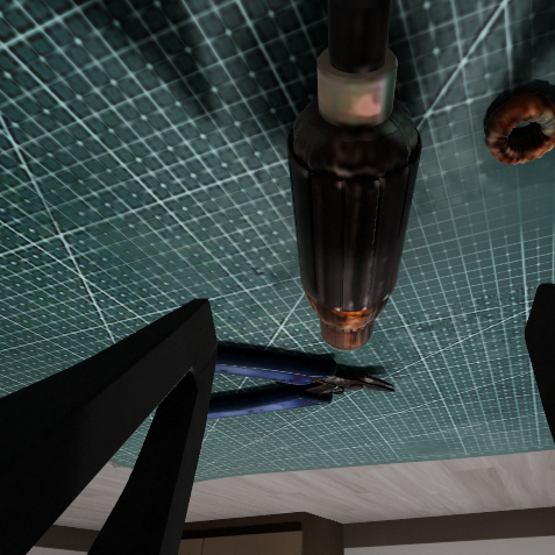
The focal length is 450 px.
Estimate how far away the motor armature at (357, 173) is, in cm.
9.6
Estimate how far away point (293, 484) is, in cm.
166.8
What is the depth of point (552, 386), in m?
0.085
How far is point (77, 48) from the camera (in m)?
0.096
